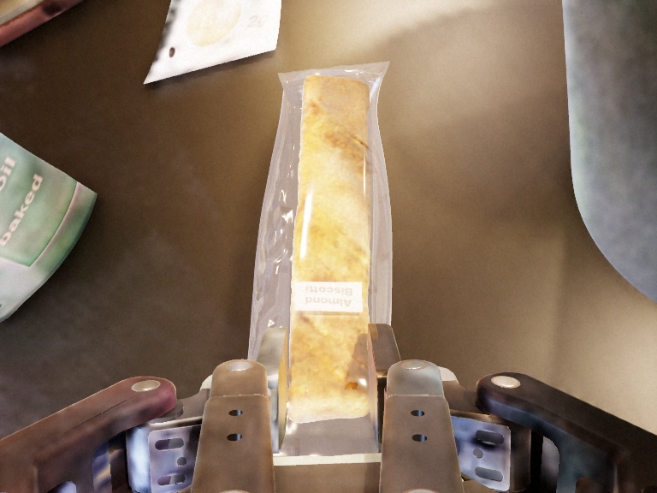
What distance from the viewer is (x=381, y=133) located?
0.395m

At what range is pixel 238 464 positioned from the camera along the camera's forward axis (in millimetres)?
97

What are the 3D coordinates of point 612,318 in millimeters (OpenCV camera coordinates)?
(145, 37, 334)

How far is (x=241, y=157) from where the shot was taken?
406 millimetres

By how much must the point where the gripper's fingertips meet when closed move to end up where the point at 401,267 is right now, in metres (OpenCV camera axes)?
(0.041, -0.021, 0.173)

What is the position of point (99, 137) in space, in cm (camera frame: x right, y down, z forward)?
(-15.0, -7.1, 43.0)

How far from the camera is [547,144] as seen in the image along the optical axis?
0.374 metres

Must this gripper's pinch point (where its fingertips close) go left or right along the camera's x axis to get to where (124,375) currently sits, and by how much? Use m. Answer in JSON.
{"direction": "left", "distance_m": 0.114}

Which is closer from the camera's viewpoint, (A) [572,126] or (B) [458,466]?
(B) [458,466]

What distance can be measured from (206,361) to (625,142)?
242 millimetres

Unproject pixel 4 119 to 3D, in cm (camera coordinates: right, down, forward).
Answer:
(-22.1, -8.7, 44.9)

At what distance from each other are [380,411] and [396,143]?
260 mm

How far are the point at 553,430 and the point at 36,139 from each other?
40.9 cm

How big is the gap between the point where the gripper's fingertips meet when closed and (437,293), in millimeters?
175

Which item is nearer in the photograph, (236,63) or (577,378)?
(577,378)

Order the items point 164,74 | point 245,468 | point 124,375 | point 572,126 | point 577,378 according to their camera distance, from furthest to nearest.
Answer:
point 164,74
point 124,375
point 577,378
point 572,126
point 245,468

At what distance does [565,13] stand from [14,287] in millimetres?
321

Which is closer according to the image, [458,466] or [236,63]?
[458,466]

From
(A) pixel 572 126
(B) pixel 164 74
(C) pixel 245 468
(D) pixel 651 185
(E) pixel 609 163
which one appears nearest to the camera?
(C) pixel 245 468

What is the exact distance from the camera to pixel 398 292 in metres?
0.358

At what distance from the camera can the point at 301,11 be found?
17.23 inches

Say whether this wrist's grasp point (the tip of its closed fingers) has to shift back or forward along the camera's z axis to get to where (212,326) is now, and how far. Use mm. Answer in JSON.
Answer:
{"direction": "forward", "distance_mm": 180}

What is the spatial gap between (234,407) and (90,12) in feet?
1.421

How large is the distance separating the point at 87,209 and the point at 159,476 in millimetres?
304

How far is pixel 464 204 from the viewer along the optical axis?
36.9cm

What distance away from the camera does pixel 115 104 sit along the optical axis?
43.7 centimetres

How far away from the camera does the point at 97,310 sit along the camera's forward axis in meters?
0.386
